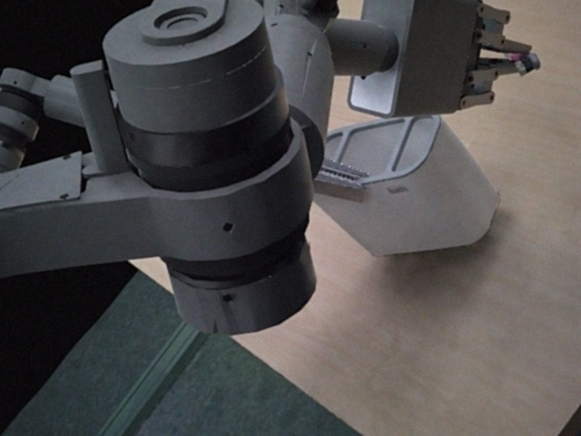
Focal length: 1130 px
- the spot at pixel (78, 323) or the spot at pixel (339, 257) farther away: The spot at pixel (78, 323).
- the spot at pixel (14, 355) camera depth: 8.5ft.
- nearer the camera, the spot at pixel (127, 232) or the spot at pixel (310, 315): The spot at pixel (127, 232).
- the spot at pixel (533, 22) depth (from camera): 4.1ft.
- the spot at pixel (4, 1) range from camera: 7.7ft.
